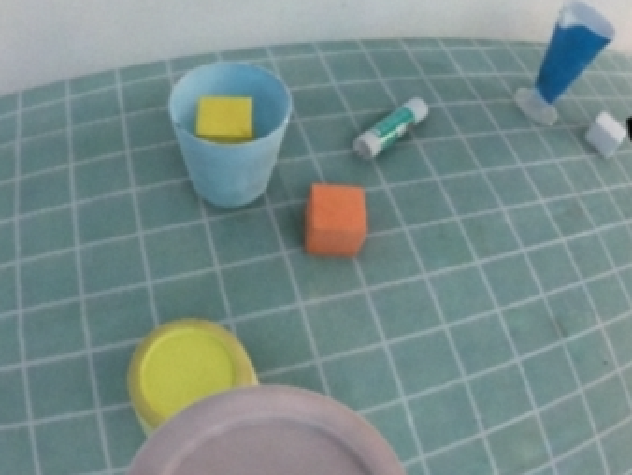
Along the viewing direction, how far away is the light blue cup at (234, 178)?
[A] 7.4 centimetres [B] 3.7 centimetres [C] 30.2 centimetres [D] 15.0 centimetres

C

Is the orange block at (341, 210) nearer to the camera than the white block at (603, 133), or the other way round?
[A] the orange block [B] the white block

A

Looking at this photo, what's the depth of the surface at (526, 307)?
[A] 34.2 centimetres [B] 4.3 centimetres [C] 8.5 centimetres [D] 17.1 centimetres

A

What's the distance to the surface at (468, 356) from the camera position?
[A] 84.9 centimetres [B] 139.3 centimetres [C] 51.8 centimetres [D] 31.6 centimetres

D

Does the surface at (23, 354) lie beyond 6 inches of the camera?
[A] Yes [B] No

A

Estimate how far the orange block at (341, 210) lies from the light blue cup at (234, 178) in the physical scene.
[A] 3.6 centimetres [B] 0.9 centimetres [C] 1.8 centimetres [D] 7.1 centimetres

D

